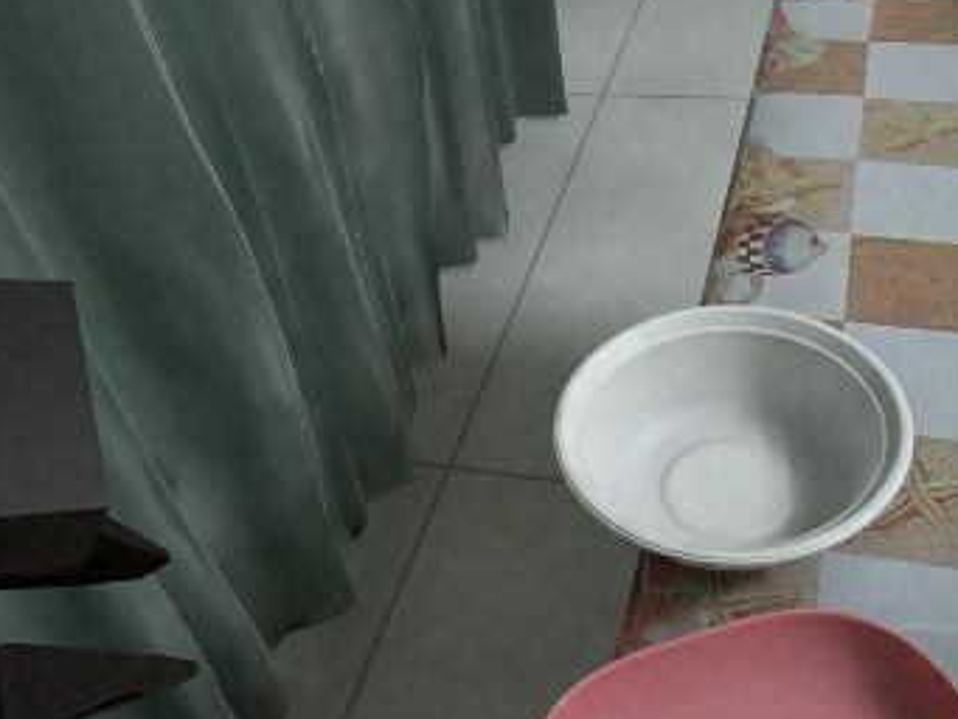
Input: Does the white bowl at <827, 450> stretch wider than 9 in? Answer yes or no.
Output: no
